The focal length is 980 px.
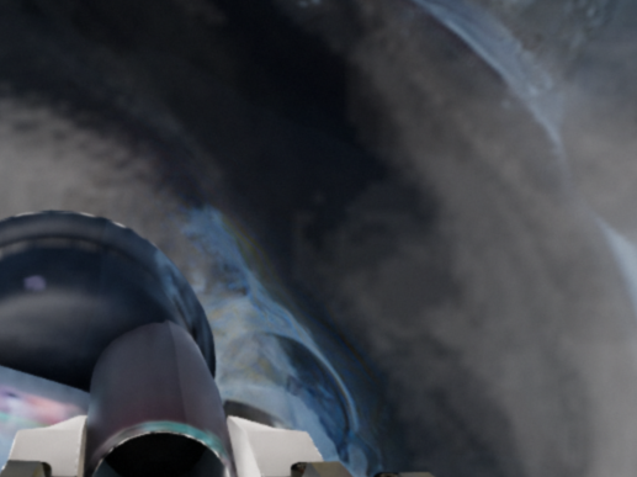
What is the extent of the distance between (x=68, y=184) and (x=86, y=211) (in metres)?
0.014

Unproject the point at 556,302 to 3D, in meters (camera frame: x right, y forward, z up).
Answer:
(0.067, 0.304, -0.018)

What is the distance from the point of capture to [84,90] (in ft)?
1.180

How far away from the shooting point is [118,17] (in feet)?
0.950

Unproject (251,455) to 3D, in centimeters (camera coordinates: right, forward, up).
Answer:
(-1.3, 18.5, -3.9)

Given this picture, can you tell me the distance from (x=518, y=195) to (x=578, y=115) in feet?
0.097

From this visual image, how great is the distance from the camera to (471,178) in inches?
11.38

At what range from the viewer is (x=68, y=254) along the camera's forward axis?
0.905ft

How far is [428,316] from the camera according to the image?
0.334 m

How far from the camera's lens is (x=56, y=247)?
0.921 feet

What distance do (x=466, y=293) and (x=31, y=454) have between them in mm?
174

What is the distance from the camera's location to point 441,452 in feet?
1.193

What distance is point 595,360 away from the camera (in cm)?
30.8

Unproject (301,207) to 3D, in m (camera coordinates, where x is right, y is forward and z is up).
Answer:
(-0.006, 0.336, 0.011)

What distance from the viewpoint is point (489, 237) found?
0.300 m
